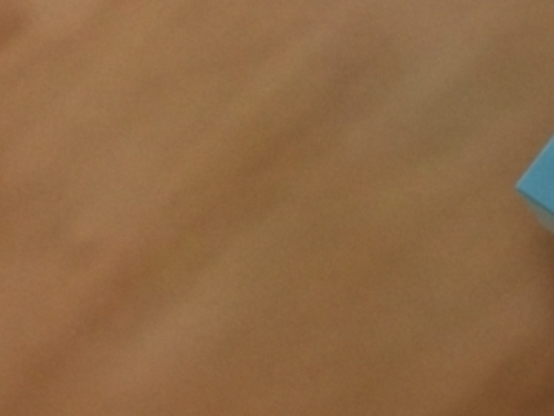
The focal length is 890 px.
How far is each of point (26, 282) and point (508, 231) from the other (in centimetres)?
15.3

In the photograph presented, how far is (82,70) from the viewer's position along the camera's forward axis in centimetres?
30.1

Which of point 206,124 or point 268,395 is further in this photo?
point 206,124

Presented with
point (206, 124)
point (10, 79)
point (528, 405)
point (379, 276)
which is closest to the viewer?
point (528, 405)

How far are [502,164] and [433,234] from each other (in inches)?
1.02

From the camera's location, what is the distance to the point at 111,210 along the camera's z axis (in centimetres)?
28.1

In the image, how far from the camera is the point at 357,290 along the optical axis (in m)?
0.238

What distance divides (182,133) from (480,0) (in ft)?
0.320

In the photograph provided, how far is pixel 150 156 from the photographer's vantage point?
0.280 meters

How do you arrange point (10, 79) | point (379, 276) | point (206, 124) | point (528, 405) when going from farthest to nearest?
point (10, 79), point (206, 124), point (379, 276), point (528, 405)

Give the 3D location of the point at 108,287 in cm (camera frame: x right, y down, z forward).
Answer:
(-5.1, 2.4, 27.4)

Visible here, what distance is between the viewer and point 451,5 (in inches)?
9.74

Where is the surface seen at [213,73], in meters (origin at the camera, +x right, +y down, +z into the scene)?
(-0.020, -0.041, 0.277)

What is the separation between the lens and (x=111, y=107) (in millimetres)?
292

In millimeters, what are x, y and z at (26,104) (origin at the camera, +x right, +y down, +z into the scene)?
(-84, -35, 308)

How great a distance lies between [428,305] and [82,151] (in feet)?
0.418

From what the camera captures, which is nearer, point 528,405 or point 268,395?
point 528,405

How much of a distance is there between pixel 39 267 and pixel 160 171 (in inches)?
2.00

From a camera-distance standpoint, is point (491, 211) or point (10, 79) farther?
point (10, 79)

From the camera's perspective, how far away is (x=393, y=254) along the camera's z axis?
0.776 ft

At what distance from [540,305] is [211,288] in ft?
0.308

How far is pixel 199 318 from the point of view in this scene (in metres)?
0.258

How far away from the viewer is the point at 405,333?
230 millimetres
